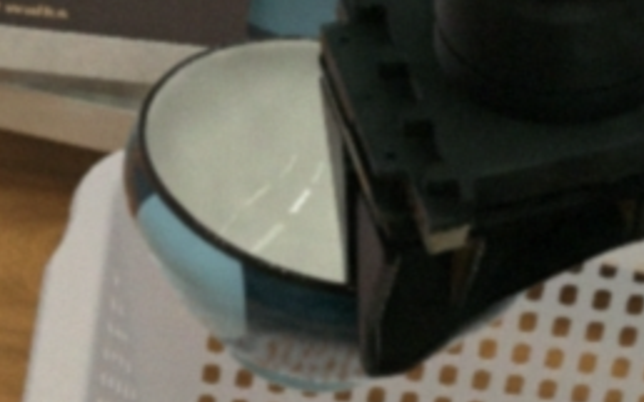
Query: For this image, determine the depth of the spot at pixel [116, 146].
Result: 970 mm
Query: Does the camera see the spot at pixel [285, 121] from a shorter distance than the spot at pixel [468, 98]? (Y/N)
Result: N
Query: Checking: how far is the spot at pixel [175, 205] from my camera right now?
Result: 706 mm
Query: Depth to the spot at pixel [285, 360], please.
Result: 721 mm
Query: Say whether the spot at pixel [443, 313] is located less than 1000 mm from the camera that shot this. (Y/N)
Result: Y
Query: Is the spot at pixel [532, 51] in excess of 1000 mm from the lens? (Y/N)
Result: N
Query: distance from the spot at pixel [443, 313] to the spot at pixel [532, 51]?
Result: 103 mm
